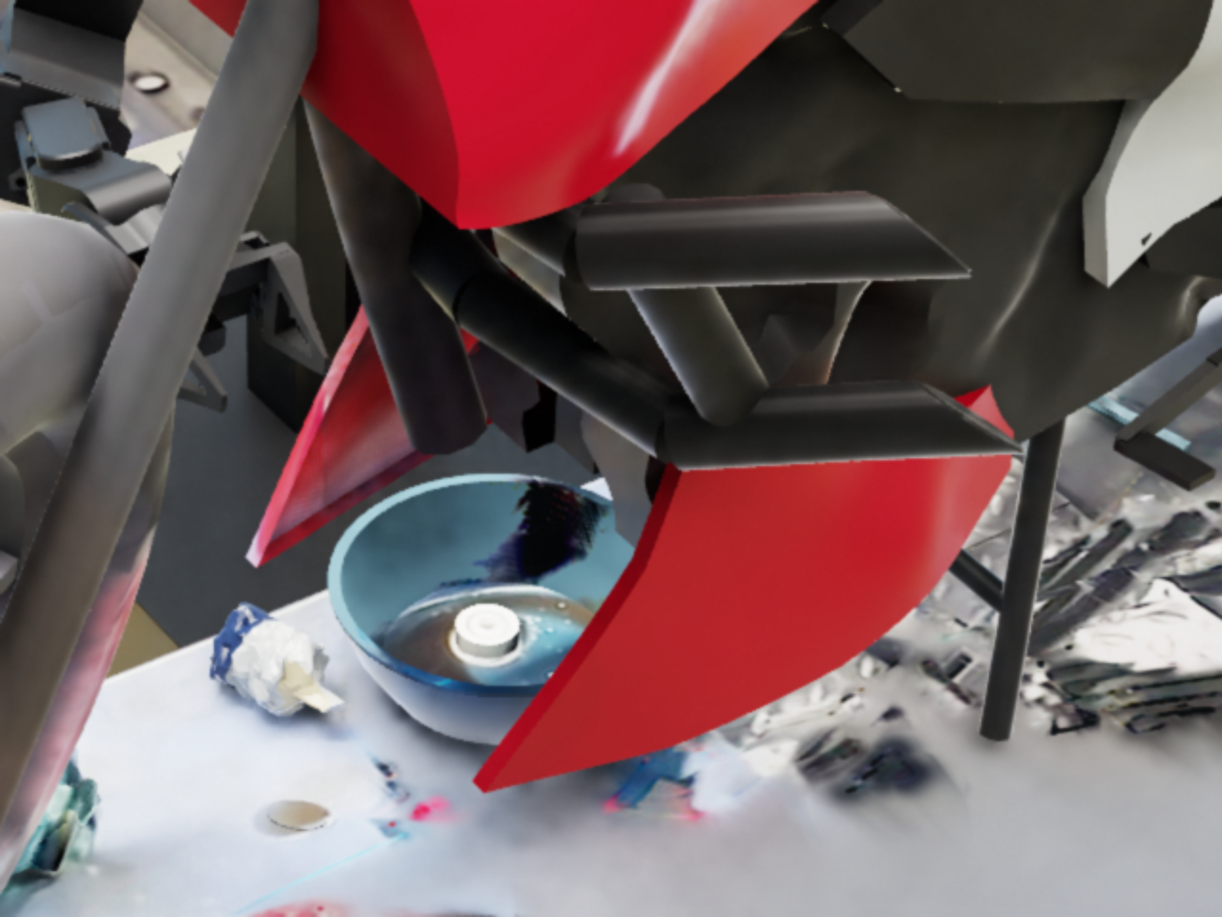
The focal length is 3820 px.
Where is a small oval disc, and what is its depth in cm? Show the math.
Location: (285, 816)
Edge pixels: (267, 810), (326, 819)
Size in the image = sqrt((326 - 267)^2 + (819 - 810)^2) = 60 px
Physical size: about 3.7 cm
Distance from the camera = focal length * physical size / size in the image = 3820 * 3.7 / 60 = 235.6 cm
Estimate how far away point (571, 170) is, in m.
1.773
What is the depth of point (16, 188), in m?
2.593
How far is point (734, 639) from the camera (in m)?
2.119
